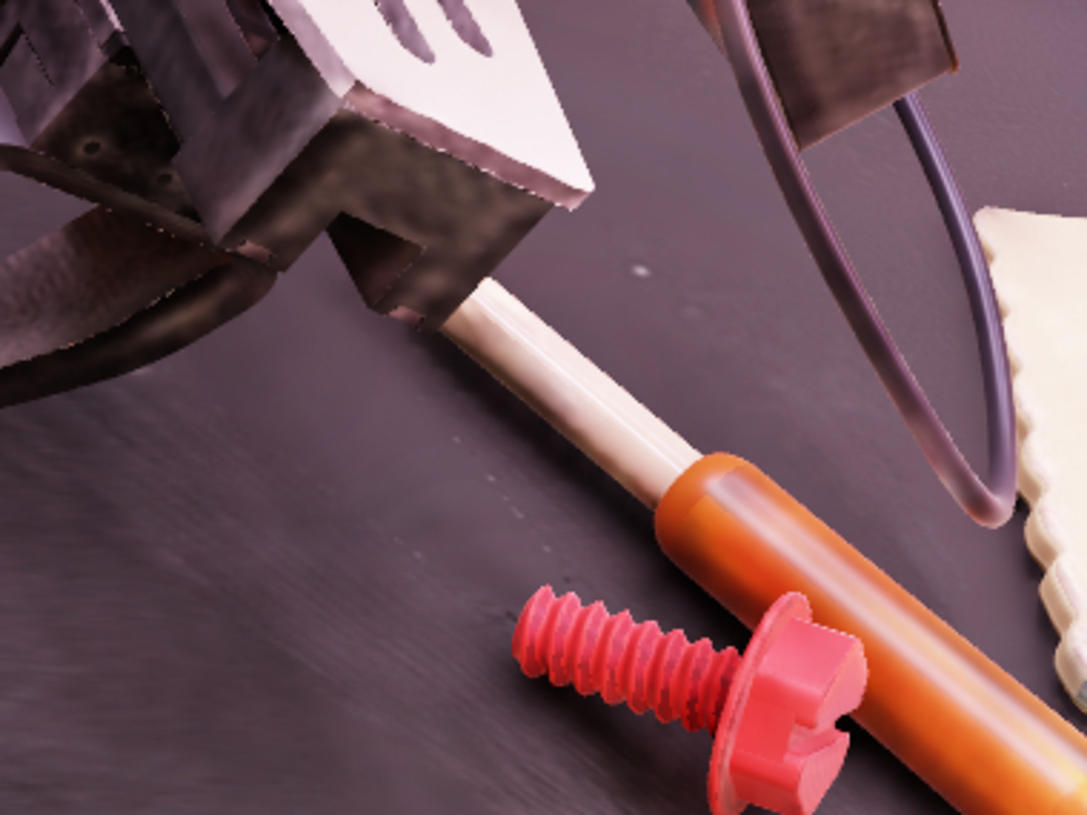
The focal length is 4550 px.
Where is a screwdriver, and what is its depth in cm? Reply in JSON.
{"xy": [1036, 767], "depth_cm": 67.1}
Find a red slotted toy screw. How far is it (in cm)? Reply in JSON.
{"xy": [750, 722], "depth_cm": 64.2}
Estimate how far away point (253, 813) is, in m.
0.614
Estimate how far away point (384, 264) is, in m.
0.523
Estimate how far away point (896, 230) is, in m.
0.801
